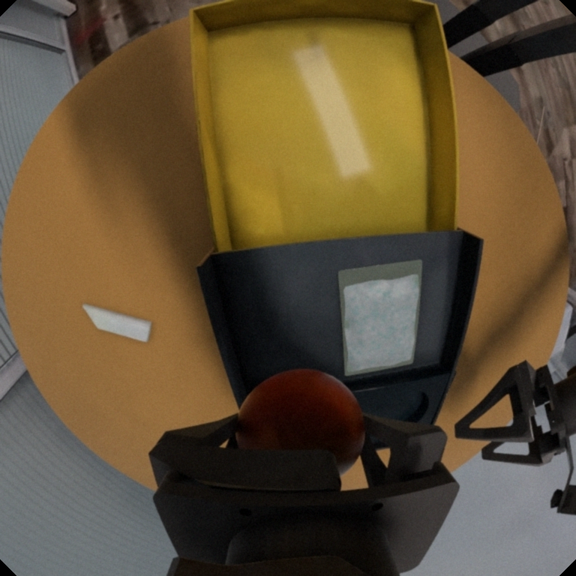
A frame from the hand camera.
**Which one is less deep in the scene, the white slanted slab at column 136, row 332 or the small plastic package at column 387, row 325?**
small plastic package

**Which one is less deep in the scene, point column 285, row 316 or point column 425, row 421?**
point column 285, row 316

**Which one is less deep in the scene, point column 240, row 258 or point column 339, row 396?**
point column 339, row 396

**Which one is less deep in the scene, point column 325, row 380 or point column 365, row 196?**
point column 325, row 380

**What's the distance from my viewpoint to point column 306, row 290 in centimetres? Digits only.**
20.3

